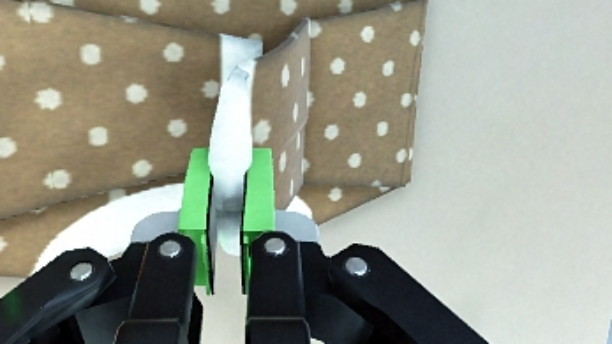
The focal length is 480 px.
- With the spot at pixel (323, 286) as zero, what's the depth of the spot at pixel (268, 138) (cm)?
- 7.1 cm.
- how far the spot at pixel (545, 0) from the spot at pixel (256, 124)
Answer in cm.
- 26.6 cm.
- Depth estimate for the spot at pixel (545, 0), please. Answer in cm.
- 33.7 cm.
- Say the depth of the spot at pixel (380, 327). Answer in cm.
- 10.1 cm.
- Tell me the distance between the camera and the spot at pixel (256, 124). Answer in cm.
- 16.9 cm.
- Range to the spot at pixel (115, 306) (cm)?
- 10.5 cm.
- For this image, determine the depth of the spot at pixel (198, 334). Answer in cm.
- 11.8 cm.
- What distance is there between the spot at pixel (198, 334) and the spot at pixel (115, 306) (cm)?
- 2.3 cm.
